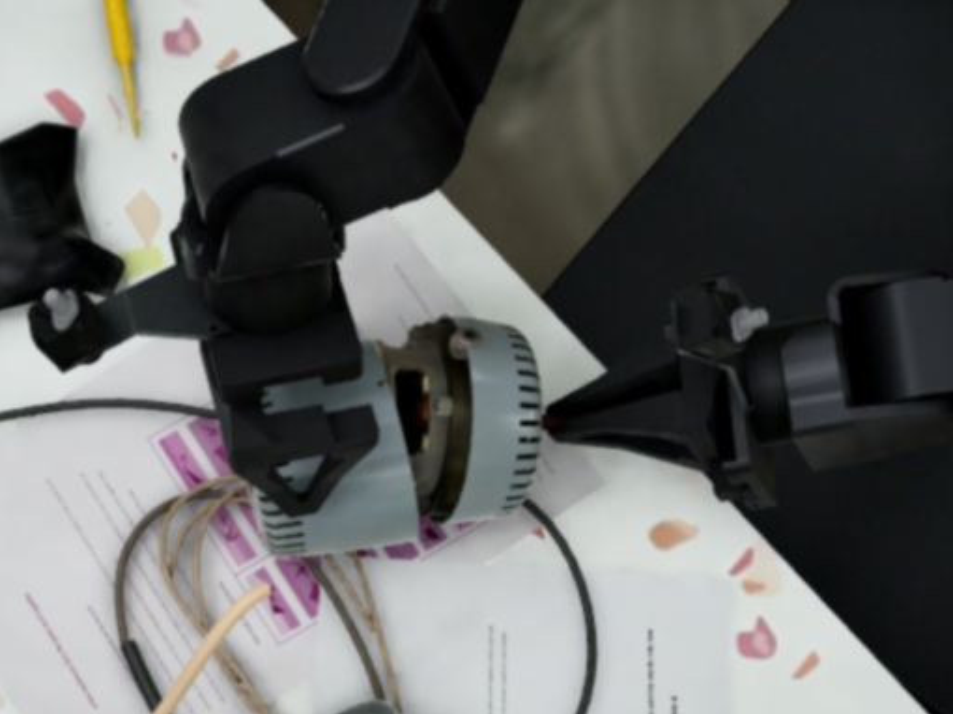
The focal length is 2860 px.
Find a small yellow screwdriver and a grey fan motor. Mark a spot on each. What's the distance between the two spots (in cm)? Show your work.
Small yellow screwdriver: pixel (126, 43), depth ≈ 148.6 cm
Grey fan motor: pixel (460, 438), depth ≈ 133.4 cm
Difference across the image ≈ 26.9 cm
Depth difference = 148.6 − 133.4 = 15.2 cm
Distance = √(difference across the image² + depth difference²) = √(26.9² + 15.2²) = 30.9 cm
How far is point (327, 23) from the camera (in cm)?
118.2
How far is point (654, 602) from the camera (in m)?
1.411
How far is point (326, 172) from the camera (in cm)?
118.2
